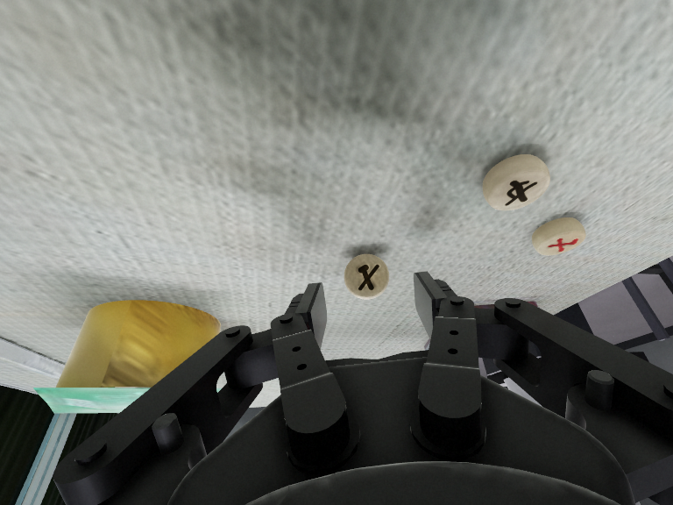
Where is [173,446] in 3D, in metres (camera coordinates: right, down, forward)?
(-0.037, 0.045, 0.074)

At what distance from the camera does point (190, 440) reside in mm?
77

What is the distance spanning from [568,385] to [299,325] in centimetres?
8.4

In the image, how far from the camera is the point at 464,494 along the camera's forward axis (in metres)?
0.024

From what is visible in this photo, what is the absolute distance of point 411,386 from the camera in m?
0.072

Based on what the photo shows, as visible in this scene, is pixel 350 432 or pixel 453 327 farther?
pixel 453 327

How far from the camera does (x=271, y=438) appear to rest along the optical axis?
6.5cm

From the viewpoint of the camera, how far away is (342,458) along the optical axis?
5.6 cm

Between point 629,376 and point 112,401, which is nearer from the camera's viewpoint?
point 629,376

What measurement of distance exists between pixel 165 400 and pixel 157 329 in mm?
144

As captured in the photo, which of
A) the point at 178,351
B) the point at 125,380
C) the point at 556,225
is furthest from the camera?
the point at 178,351

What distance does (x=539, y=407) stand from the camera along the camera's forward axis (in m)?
0.061

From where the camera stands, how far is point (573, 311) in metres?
0.512

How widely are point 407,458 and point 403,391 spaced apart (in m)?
0.018

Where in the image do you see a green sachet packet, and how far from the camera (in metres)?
(70, 402), 0.202 metres

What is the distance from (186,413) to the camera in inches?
3.27

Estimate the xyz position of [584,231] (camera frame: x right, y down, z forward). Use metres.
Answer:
(0.131, -0.011, 0.145)
